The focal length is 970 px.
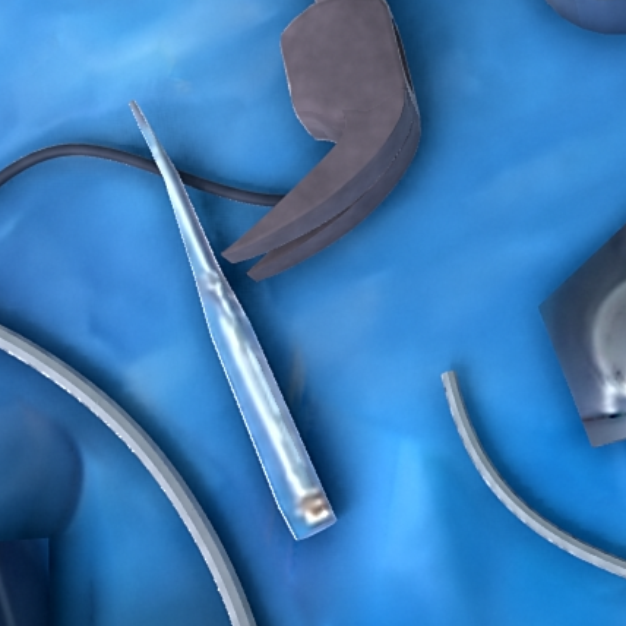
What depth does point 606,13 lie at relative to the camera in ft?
0.82

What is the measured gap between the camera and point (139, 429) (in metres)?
0.27

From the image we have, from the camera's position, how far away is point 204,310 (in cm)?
26.9

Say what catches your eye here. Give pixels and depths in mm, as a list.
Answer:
- tape roll (604, 0): 244 mm
- light grey cord (182, 499): 260 mm

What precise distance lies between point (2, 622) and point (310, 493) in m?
0.08

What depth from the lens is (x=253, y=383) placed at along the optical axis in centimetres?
25.6

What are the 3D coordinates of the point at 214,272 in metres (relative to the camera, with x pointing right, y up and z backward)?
(-0.027, 0.011, -0.270)

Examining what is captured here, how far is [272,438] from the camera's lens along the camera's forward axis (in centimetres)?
25.0

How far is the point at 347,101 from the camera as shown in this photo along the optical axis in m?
0.25

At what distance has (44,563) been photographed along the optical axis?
0.890 ft

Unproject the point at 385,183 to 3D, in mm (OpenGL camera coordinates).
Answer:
(20, 35, -261)

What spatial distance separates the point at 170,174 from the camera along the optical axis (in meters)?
0.28

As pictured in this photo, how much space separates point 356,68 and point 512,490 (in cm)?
11.6
